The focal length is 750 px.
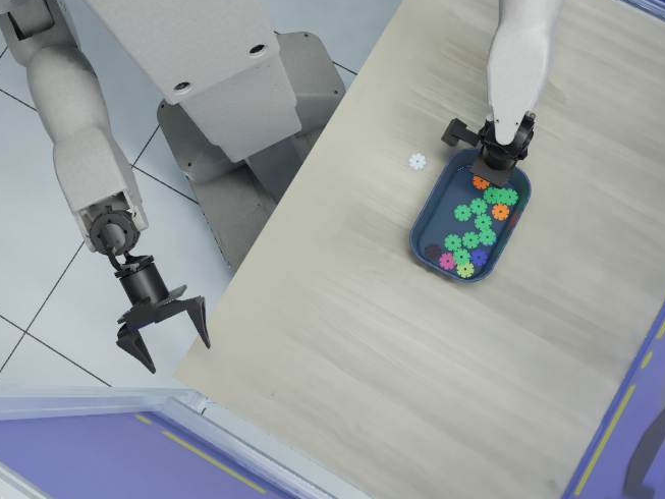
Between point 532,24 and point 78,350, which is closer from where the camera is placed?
point 532,24

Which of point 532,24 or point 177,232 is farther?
point 177,232

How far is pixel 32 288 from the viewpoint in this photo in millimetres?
2320

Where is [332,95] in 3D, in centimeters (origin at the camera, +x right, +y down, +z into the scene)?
(0.0, -39.9, 193.2)

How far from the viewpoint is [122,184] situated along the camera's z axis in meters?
1.114

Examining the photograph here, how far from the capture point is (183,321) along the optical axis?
2.251 metres

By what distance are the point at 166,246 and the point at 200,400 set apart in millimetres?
897

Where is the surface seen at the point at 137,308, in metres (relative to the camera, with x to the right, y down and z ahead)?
(-0.272, 0.082, 1.055)

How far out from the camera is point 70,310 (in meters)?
2.294

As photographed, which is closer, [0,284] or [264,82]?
[264,82]

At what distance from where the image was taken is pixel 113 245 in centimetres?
109.7

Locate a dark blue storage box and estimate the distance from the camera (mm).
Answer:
(459, 190), 1470 mm

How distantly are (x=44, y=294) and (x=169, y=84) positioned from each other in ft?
4.825

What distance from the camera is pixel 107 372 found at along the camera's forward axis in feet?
7.368

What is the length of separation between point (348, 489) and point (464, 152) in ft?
3.674

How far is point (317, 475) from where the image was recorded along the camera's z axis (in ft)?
6.973

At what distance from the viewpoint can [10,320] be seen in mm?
2308

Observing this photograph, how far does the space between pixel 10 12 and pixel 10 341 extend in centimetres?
135.7
